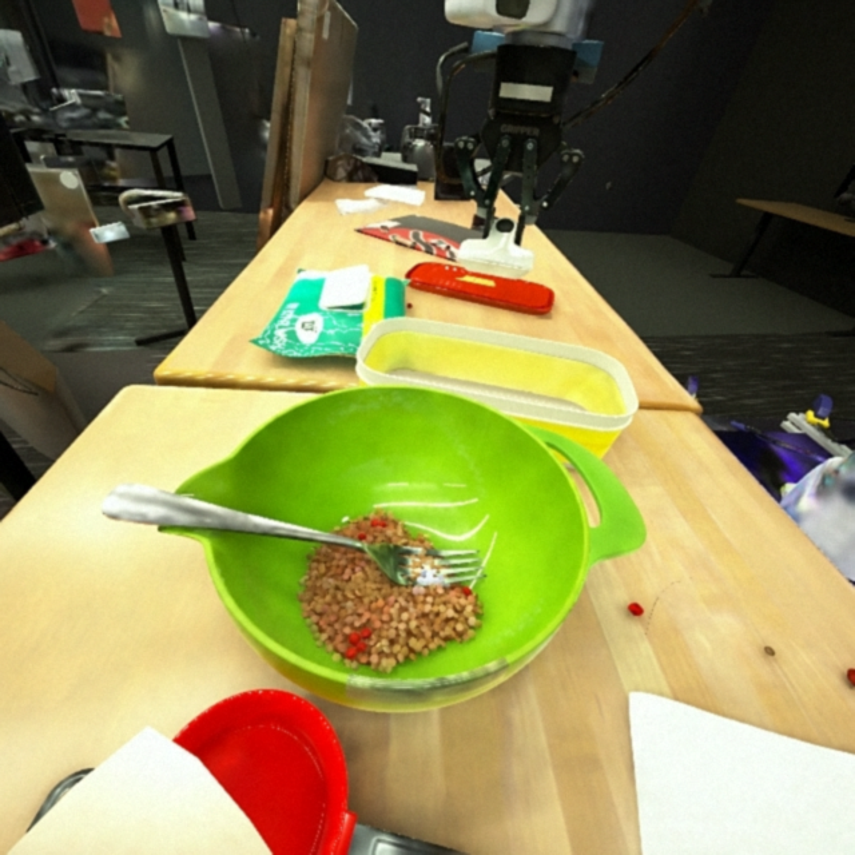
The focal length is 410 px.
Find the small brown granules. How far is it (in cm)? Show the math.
Pixel: (378, 624)
Opposite edges: (326, 646), (436, 555)
Span in pixels = √((436 - 326)² + (646 - 555)²) = 143 px
True span ≈ 8.5 cm
Distance = focal length · true span / span in pixels = 410 · 8.5 / 143 = 24.4 cm
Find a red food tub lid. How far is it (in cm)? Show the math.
Pixel: (523, 294)
Opposite edges: (407, 272), (553, 303)
Span in pixels = √((553 - 407)² + (303 - 272)²) = 149 px
True span ≈ 24.6 cm
Distance = focal length · true span / span in pixels = 410 · 24.6 / 149 = 67.7 cm
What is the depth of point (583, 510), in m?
0.210
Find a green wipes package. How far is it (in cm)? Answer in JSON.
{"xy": [327, 318], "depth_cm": 45.0}
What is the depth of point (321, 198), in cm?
107.0
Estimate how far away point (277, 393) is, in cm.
40.8
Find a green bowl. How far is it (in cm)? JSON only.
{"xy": [397, 440], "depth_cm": 30.1}
